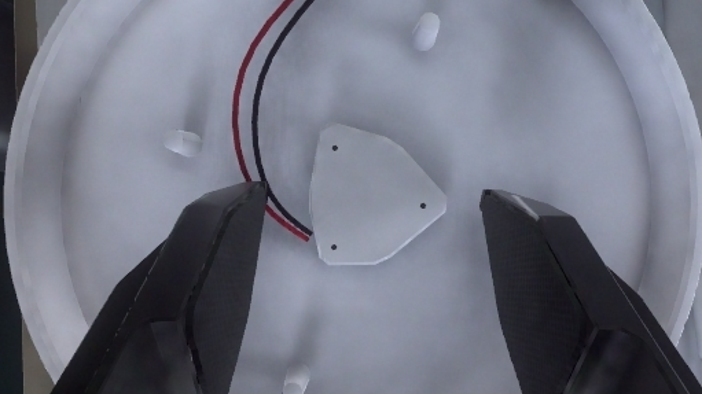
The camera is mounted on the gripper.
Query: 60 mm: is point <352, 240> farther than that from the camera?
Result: Yes.
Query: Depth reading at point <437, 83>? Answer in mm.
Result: About 122 mm.
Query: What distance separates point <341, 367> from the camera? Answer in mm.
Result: About 123 mm.
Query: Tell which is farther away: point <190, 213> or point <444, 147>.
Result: Point <444, 147>.
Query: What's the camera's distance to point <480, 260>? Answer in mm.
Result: About 122 mm.
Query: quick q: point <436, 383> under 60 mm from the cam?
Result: No.
